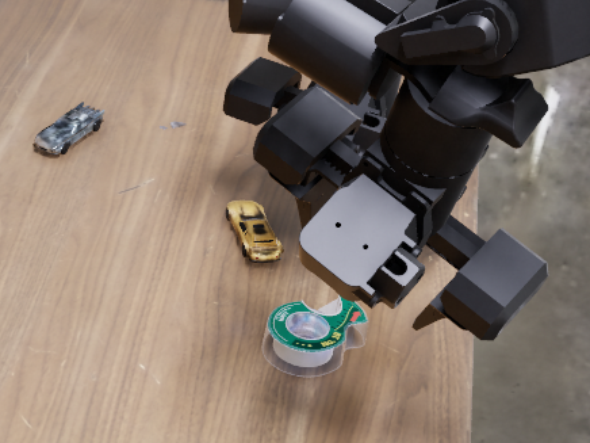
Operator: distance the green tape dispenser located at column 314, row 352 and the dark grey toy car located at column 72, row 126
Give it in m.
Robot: About 0.335 m
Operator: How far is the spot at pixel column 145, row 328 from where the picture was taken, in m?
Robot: About 1.055 m
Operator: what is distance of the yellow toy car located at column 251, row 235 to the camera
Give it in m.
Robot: About 1.140 m
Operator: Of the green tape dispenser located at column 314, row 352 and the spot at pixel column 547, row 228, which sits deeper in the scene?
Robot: The spot at pixel column 547, row 228
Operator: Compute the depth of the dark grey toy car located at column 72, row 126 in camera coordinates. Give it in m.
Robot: About 1.238 m
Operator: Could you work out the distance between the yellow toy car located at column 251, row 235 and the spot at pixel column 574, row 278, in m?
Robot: About 0.860 m
